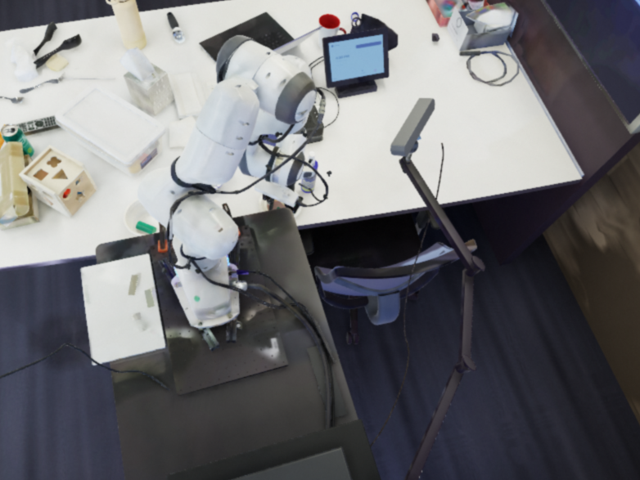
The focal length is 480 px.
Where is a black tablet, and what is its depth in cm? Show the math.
Location: (362, 60)
Edges: (324, 68), (388, 58)
Span in pixels = √((388 − 324)² + (68 − 58)²) = 65 px
Physical span ≈ 26.2 cm
Depth = focal length × physical span / span in pixels = 480 × 26.2 / 65 = 193.5 cm
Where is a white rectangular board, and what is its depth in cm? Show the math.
Location: (112, 320)
Edges: (85, 315), (157, 302)
Span in pixels = √((157 − 85)² + (315 − 302)²) = 73 px
Physical span ≈ 19.4 cm
Depth = focal length × physical span / span in pixels = 480 × 19.4 / 73 = 127.6 cm
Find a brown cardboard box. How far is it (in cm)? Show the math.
Location: (14, 195)
Edges: (9, 141), (17, 227)
Span in pixels = √((17 − 9)² + (227 − 141)²) = 86 px
Physical span ≈ 28.5 cm
Depth = focal length × physical span / span in pixels = 480 × 28.5 / 86 = 159.1 cm
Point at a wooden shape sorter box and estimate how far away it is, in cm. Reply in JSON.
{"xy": [49, 163], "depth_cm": 158.4}
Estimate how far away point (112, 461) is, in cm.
200.4
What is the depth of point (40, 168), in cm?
153.5
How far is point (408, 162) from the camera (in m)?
1.115
